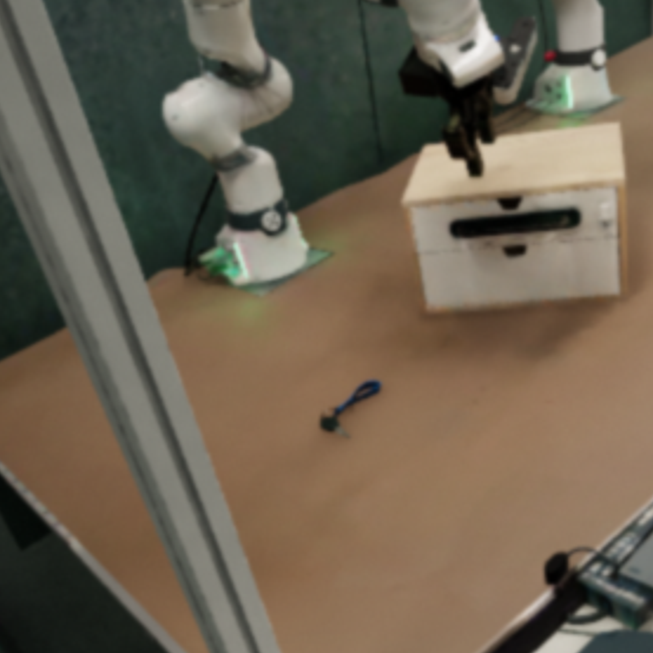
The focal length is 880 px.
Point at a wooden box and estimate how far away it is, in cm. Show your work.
Position in the image: (498, 225)
Endpoints: (405, 226), (626, 211)
Size in the image = √((626 − 405)² + (226 − 211)²) = 222 px
Real size ≈ 34.6 cm
Distance from the camera = focal length × real size ÷ size in the image = 880 × 34.6 ÷ 222 = 137.2 cm
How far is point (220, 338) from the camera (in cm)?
159.8
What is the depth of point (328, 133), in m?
2.037
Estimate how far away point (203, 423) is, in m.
1.376
